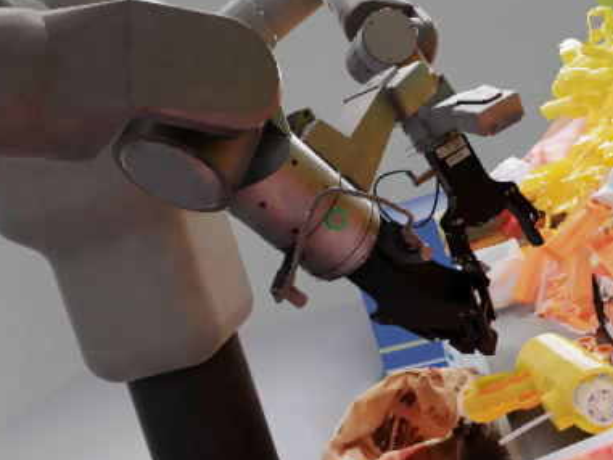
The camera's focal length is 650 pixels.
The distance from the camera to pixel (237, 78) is 299 mm.
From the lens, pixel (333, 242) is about 367 mm away.
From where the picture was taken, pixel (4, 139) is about 276 mm away.
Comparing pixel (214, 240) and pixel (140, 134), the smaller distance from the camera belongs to pixel (140, 134).
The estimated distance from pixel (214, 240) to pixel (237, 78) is 396 mm.
